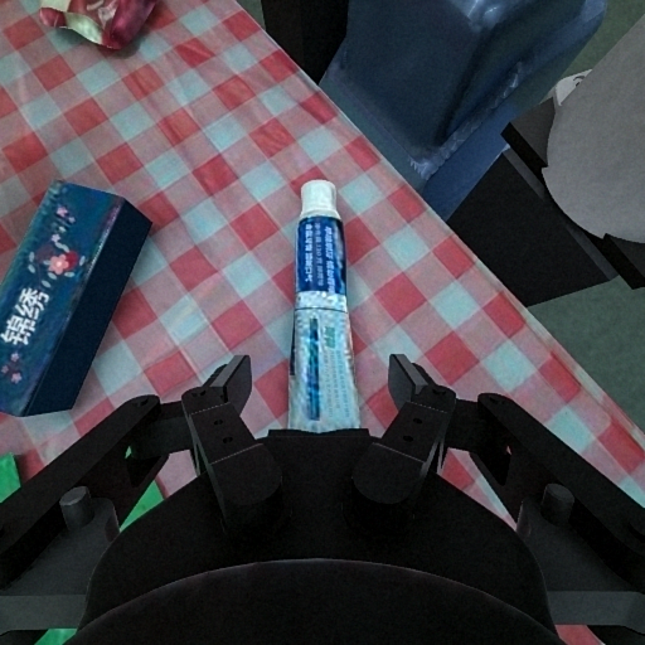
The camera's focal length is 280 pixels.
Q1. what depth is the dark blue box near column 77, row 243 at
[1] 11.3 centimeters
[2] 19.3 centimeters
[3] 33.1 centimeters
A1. [2] 19.3 centimeters

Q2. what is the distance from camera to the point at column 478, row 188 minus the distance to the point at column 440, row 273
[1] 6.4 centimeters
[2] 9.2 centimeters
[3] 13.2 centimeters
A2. [1] 6.4 centimeters

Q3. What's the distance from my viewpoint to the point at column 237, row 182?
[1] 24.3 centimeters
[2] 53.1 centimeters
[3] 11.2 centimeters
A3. [1] 24.3 centimeters

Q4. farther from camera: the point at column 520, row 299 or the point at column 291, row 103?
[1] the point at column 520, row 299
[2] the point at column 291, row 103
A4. [1] the point at column 520, row 299

